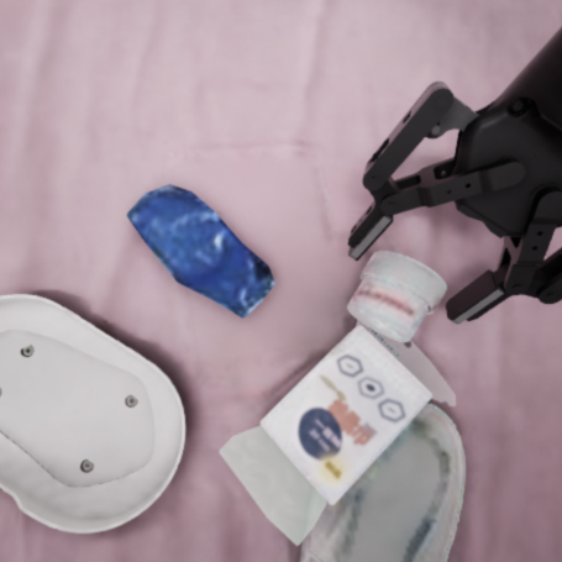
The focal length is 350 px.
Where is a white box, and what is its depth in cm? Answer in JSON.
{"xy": [306, 461], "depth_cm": 23.8}
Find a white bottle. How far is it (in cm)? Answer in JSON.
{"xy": [371, 305], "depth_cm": 23.5}
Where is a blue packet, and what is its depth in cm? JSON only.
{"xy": [201, 235], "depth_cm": 24.6}
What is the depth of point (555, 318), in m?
0.31
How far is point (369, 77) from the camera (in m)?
0.31
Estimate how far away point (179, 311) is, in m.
0.26
